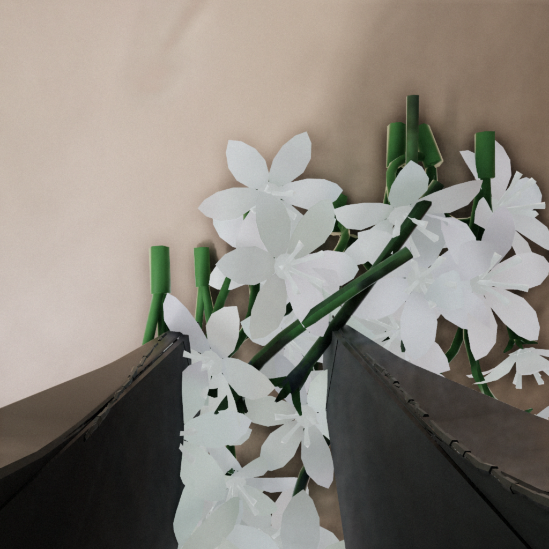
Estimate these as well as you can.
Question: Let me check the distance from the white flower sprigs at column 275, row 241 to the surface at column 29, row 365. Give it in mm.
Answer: 78

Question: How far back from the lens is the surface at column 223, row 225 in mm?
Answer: 111

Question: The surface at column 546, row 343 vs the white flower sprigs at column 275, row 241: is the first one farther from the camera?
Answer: Yes

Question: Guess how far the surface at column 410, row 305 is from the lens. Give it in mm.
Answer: 96

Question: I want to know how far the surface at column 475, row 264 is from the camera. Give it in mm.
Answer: 94

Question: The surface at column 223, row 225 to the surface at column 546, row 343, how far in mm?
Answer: 83

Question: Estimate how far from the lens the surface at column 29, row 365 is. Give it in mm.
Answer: 126

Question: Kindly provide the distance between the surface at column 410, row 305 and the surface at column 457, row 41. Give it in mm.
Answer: 61

